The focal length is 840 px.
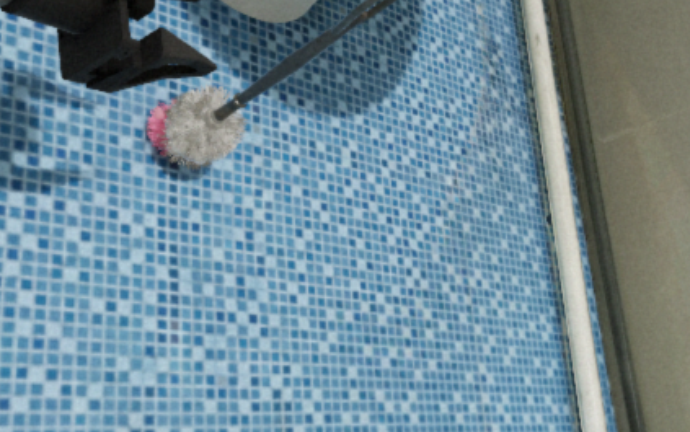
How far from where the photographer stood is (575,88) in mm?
1377

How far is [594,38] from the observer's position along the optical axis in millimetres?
1402

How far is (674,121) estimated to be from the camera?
1.260 m

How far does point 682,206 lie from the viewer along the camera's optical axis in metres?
1.227

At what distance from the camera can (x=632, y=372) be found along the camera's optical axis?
4.002ft

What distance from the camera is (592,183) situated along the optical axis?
4.330 ft

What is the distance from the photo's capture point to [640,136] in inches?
51.28

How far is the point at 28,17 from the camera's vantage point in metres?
0.519

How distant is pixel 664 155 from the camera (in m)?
1.263

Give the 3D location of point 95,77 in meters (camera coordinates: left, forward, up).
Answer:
(0.163, 0.563, 0.091)

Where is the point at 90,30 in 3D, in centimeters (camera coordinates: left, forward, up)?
(15.9, 54.1, 11.7)
